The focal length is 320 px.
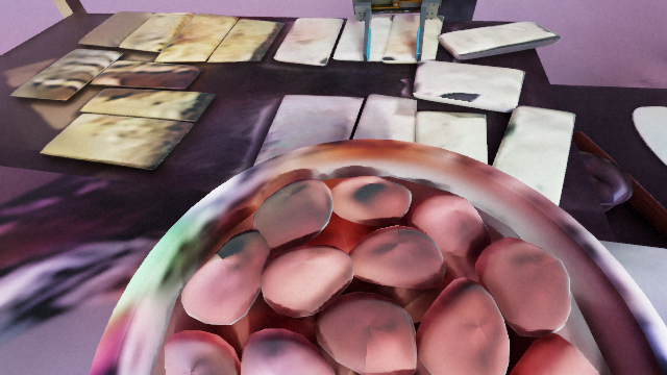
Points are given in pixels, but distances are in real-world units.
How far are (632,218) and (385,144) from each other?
1.626 ft

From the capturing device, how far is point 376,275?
173 mm

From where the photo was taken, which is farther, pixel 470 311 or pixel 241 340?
pixel 241 340

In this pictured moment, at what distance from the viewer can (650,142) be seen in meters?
0.575

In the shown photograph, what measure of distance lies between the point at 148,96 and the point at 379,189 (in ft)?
1.489

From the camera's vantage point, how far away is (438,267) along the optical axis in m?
0.170

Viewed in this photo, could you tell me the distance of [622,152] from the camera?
22.35 inches

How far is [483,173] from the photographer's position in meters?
0.203

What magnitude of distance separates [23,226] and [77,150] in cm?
15.6

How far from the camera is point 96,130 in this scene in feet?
1.449

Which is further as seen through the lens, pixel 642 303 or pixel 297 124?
pixel 297 124

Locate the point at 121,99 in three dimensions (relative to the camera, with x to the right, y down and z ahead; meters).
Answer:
(-0.329, -0.137, 0.490)

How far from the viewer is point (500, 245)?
0.164 m

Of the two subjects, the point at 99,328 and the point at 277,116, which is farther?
the point at 277,116

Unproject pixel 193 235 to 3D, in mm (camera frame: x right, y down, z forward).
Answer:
(-86, 30, 193)

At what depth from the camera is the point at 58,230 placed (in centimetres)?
29.0

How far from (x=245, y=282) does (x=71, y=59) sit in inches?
26.54

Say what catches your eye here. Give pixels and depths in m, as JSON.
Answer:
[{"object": "white packet", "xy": [452, 77], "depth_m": 0.460}, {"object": "reddish-brown packet", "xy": [163, 76], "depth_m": 0.527}, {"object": "whitish packet", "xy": [306, 43], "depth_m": 0.564}]
